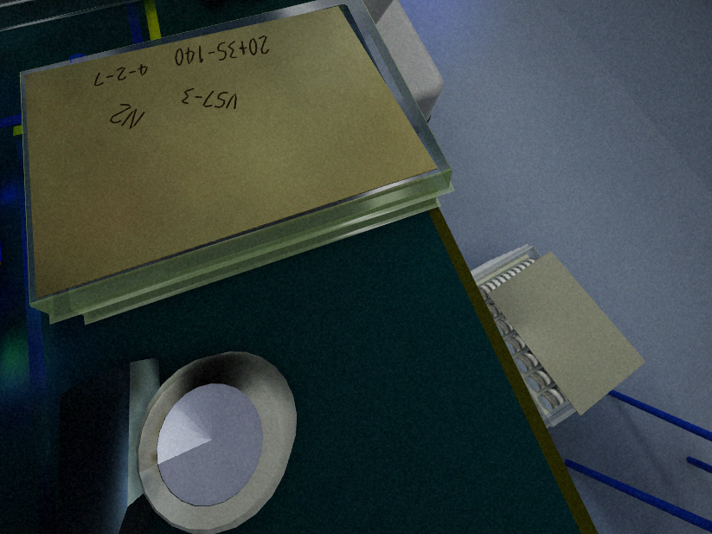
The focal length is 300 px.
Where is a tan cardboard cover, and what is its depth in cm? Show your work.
Position in the image: (132, 164)
Endpoints: (30, 187), (379, 73)
Span in the image = sqrt((379 - 30)**2 + (187 - 73)**2) = 367 px
Physical span ~ 34.9 cm
Depth = focal length * physical span / span in the image = 300 * 34.9 / 367 = 28.5 cm
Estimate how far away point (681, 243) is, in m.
1.132
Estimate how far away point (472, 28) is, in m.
1.459
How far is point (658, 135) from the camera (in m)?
1.278
